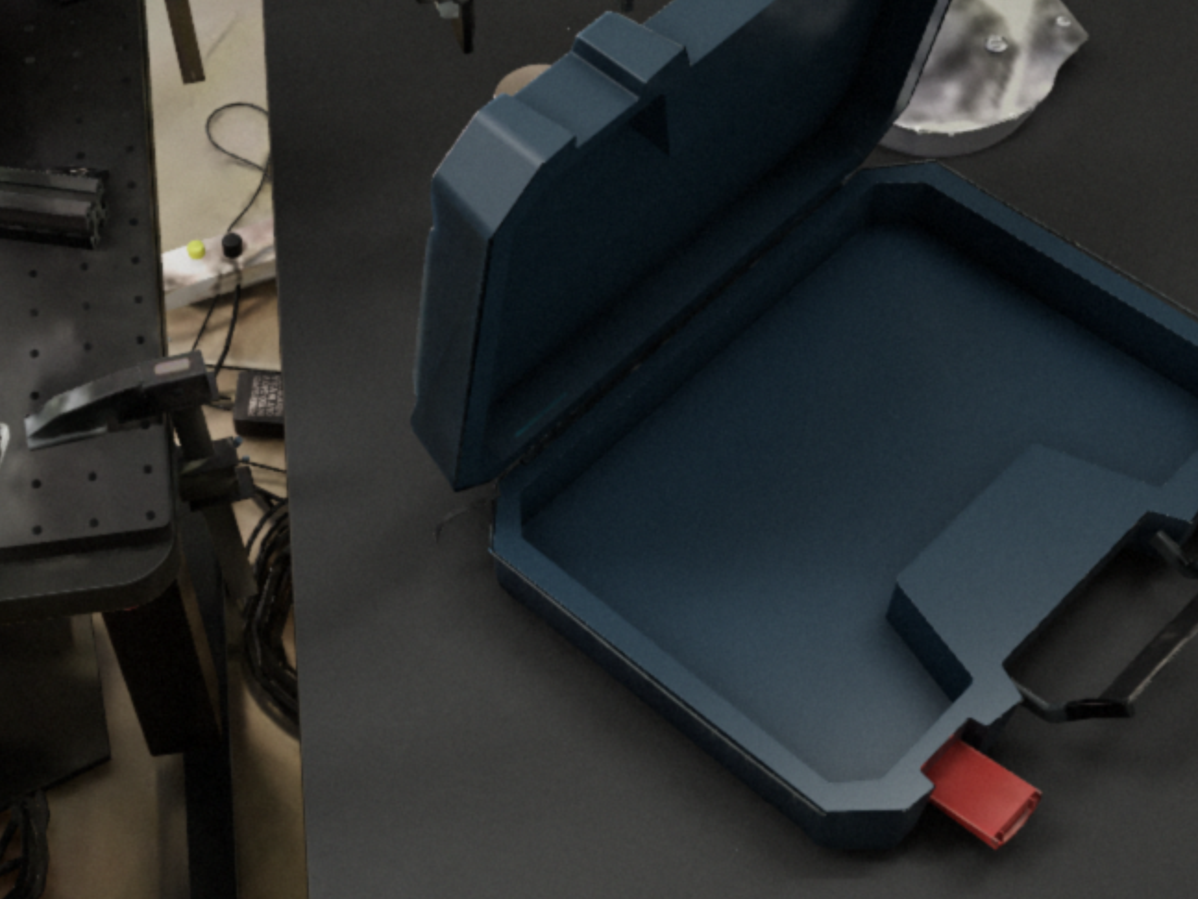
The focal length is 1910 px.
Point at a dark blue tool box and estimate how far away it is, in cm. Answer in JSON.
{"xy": [805, 583], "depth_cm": 103.7}
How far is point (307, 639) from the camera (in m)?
1.056
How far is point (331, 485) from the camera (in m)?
1.112
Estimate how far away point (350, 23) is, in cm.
132.8
